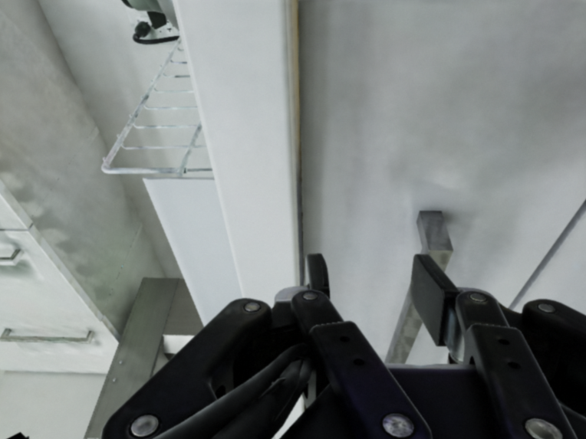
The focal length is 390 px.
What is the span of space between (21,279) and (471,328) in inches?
37.64

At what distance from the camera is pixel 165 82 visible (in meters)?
0.833

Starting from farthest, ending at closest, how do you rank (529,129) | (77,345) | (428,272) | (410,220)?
(77,345)
(410,220)
(529,129)
(428,272)

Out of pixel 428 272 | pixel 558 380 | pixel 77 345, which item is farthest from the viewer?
pixel 77 345

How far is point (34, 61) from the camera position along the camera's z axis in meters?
0.718

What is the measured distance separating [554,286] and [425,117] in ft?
0.600

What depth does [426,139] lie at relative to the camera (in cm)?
18.9

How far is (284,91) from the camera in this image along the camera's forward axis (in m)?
0.149

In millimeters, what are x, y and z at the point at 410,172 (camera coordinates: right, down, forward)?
(62, -25, 204)

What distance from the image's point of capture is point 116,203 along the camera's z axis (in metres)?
1.017

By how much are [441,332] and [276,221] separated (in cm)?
9.9

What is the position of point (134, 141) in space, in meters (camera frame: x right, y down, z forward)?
(-0.389, -0.192, 0.950)

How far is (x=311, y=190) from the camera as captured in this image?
0.712 feet

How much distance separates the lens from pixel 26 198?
27.56 inches

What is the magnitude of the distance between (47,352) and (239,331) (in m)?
1.253

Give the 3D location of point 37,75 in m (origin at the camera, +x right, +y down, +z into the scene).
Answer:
(-0.479, -0.270, 0.724)

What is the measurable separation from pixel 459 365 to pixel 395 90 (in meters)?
0.120

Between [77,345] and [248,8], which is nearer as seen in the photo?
[248,8]

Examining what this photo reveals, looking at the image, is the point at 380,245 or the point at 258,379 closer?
the point at 258,379

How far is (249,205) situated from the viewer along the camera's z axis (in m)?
0.195

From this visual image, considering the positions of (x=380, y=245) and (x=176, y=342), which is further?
(x=176, y=342)

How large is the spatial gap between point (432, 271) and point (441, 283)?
1.0 centimetres

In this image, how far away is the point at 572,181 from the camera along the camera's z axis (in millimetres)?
203
